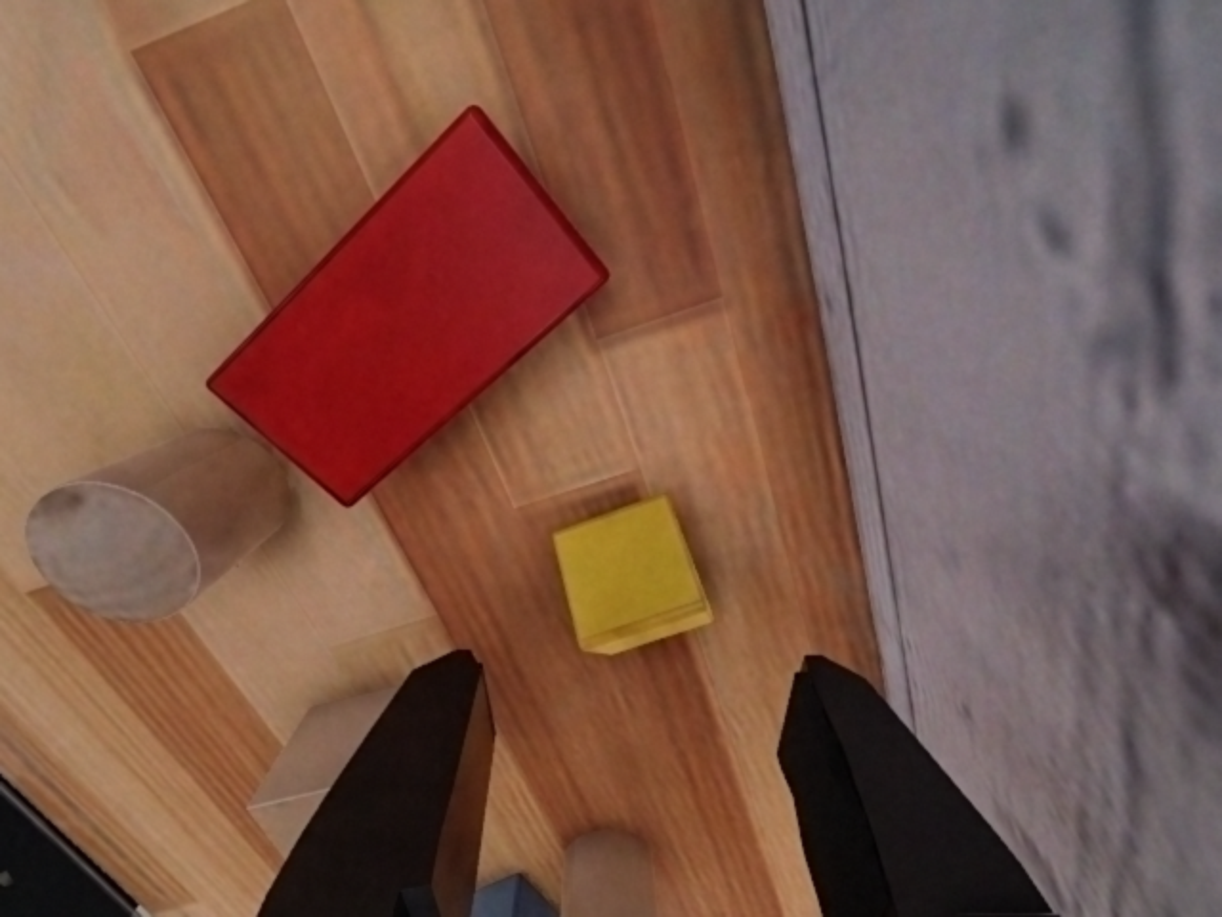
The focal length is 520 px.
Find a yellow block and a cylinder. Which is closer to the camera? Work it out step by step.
Yellow block: at (629, 554), depth ≈ 11.8 cm
Cylinder: at (172, 539), depth ≈ 9.0 cm
Depths: 9.0 < 11.8
Closer: cylinder
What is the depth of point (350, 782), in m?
0.066
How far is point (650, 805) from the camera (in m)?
0.160
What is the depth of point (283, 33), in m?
0.090
